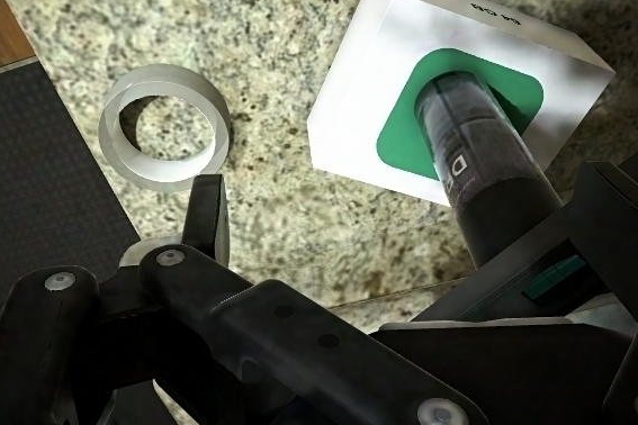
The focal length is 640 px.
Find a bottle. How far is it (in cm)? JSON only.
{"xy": [452, 138], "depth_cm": 36.7}
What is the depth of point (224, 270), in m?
0.109
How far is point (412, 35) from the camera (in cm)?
40.7
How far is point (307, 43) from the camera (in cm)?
48.0
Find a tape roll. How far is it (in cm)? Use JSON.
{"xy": [177, 171], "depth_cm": 52.3}
